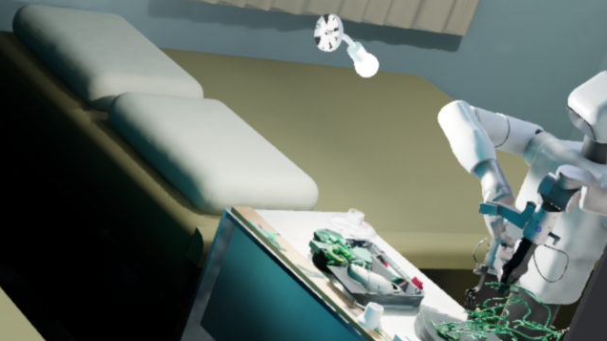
The distance from the camera to the white lamp holder near (340, 221) is 4.80 m.
Relative to the camera, the brown board near (328, 291) sits at a depth of 4.34 m.
Measured from the camera, the spot at (115, 122) is 5.11 m away.
The camera depth at the spot at (429, 164) is 5.87 m.
